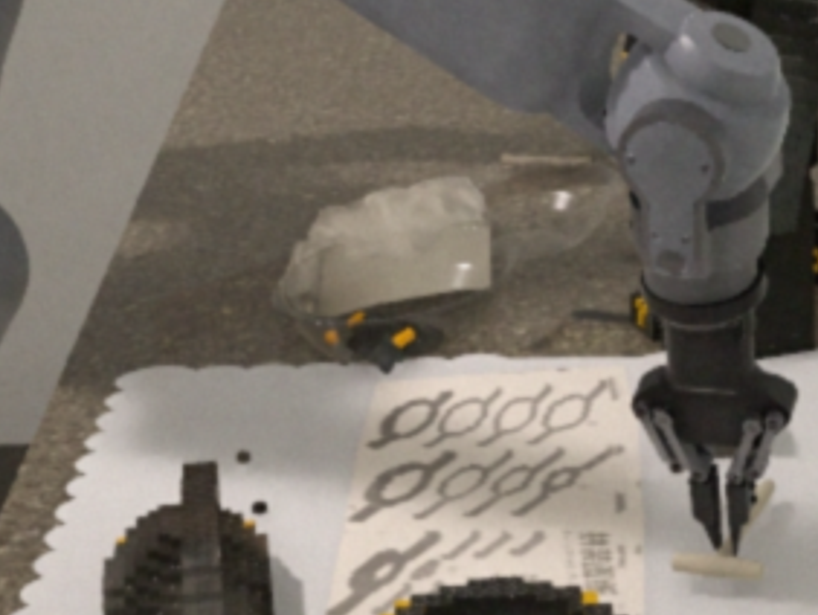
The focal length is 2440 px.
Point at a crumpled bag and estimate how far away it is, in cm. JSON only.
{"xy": [381, 230], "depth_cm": 194.2}
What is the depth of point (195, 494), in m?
1.457
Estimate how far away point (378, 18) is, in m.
1.319
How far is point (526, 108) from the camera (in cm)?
130.9
